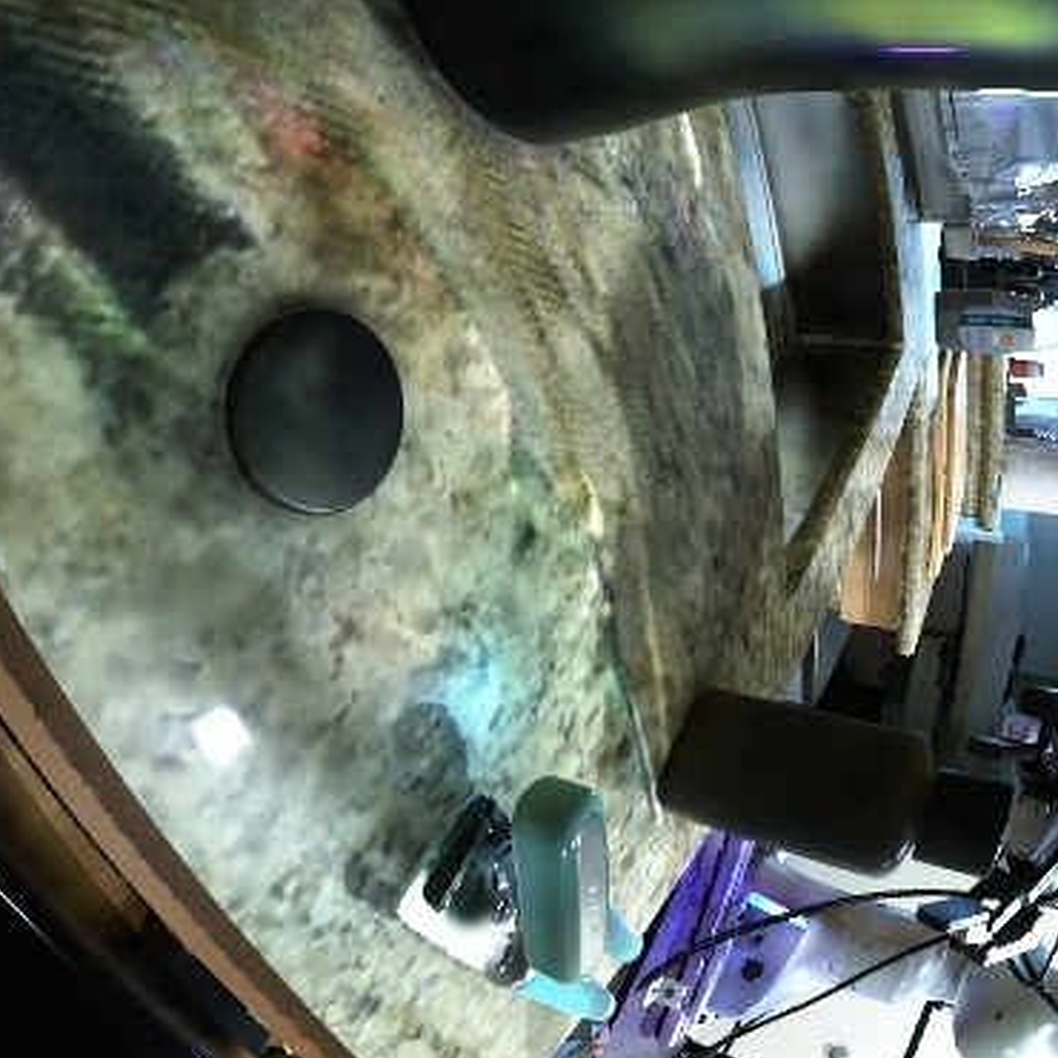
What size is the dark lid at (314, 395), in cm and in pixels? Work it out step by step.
True span ~ 4.8 cm
Opposite edges: (314, 308), (314, 517)
Apparent span = 517 - 308 = 209 px
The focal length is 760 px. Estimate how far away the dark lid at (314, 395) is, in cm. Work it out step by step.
Distance = focal length * true span / apparent span = 760 * 4.8 / 209 = 17.5 cm
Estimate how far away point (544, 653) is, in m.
0.26
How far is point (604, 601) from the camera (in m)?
0.29
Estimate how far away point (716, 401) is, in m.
0.34
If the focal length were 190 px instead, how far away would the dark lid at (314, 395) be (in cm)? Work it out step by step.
Distance = focal length * true span / apparent span = 190 * 4.8 / 209 = 4.4 cm
